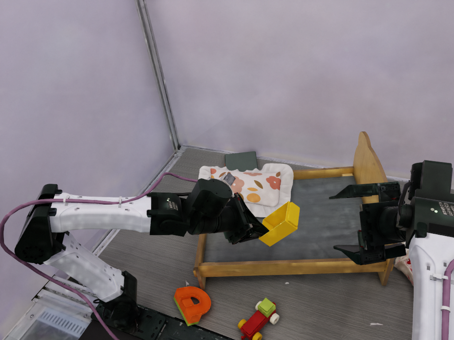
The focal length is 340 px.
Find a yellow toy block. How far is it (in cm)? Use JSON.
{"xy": [287, 223], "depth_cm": 74.7}
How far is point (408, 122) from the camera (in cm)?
110.5
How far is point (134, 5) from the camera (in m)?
1.19
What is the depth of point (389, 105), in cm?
109.3
